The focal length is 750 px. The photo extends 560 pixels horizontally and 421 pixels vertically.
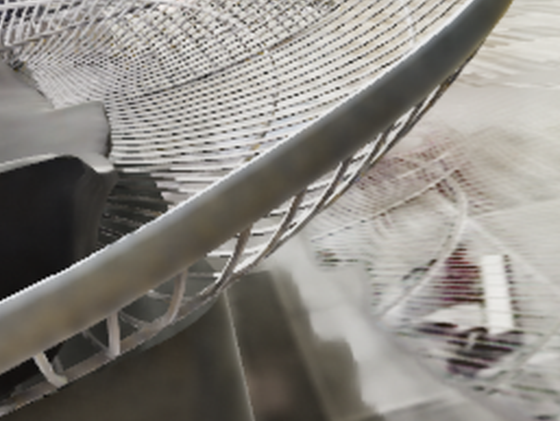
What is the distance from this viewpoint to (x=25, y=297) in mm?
104

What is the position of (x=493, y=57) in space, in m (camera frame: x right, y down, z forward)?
(0.234, -0.163, 0.817)

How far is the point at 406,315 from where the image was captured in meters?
0.28

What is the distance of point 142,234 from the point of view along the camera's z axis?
0.362 ft

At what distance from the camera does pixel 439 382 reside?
9.02 inches

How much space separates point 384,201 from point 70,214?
286 millimetres

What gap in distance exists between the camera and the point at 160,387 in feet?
0.56

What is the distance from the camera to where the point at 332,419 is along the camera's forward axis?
0.22m

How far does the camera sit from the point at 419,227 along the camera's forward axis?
1.192ft

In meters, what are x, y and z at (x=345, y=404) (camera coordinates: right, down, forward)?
(0.020, 0.061, 0.227)

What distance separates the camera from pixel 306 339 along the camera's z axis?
10.75 inches

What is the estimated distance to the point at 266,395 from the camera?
0.788ft

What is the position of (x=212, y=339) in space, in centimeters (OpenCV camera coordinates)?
(-1.6, 3.1, 17.7)

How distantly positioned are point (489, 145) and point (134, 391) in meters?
0.37

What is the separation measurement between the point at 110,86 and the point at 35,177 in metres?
0.21
